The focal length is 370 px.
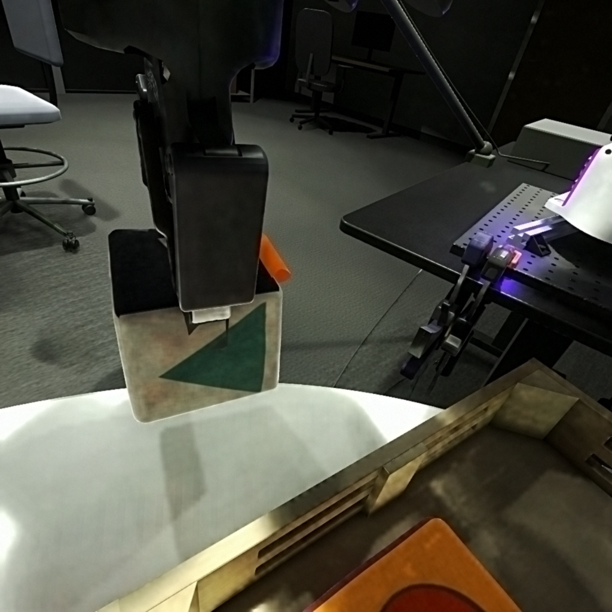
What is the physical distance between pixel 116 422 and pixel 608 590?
309mm

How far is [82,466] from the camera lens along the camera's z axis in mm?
226

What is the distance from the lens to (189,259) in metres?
0.118

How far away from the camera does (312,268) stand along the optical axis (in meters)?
1.883

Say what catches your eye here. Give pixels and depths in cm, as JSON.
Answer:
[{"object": "chair", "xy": [26, 15], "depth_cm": 143.6}]

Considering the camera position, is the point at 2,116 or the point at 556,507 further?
the point at 2,116

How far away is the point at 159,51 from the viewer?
110 millimetres

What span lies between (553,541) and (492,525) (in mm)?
36

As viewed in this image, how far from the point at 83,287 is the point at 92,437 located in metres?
1.492

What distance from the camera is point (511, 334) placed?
135.6 centimetres

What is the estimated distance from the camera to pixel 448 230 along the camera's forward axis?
542 mm

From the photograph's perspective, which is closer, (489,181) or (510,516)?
(510,516)

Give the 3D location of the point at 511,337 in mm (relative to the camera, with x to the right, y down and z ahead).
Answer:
(750, 114, 1359)

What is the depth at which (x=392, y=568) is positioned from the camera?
13.1 centimetres

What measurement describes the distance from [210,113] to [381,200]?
511 millimetres

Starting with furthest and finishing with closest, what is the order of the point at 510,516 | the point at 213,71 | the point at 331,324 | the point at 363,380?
the point at 331,324 → the point at 363,380 → the point at 510,516 → the point at 213,71

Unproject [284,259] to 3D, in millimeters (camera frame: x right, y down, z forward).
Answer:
(-109, -238, 1916)

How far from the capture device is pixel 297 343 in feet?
4.669
